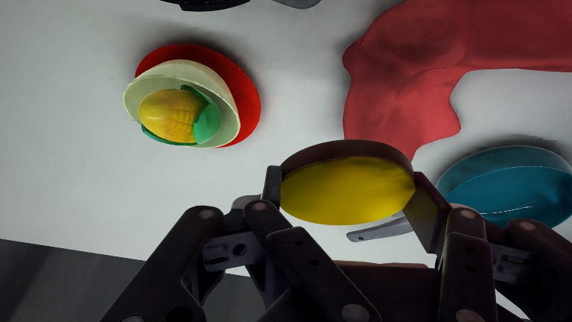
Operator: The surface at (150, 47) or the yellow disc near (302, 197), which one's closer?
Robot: the yellow disc near (302, 197)
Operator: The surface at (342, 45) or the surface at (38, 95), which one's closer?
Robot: the surface at (342, 45)
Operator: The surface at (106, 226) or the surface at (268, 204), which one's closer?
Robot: the surface at (268, 204)
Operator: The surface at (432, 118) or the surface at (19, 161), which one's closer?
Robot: the surface at (432, 118)
